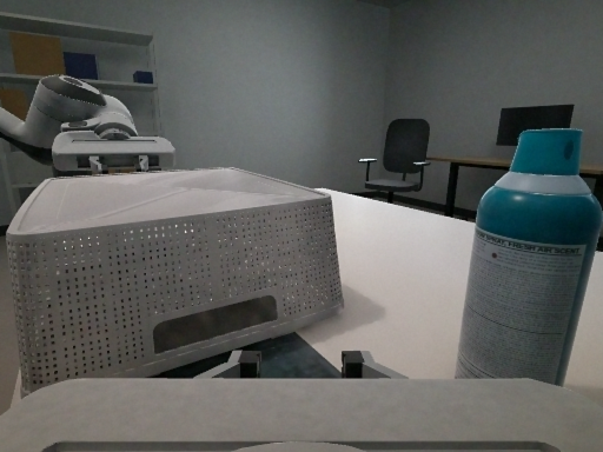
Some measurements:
<question>what depth is the gray basket at (x=295, y=244) at</question>
<answer>13.2 in.</answer>
<question>What's the camera-distance offset of point (x=403, y=248) beyond point (x=390, y=357)?</question>
<answer>11.6 in.</answer>
<question>How much further away from here is point (x=40, y=119) than point (x=117, y=416)?</question>
<answer>21.5 in.</answer>
<question>I want the one farther from the camera, point (x=535, y=371) or point (x=217, y=347).</question>
<answer>Point (x=217, y=347).</answer>
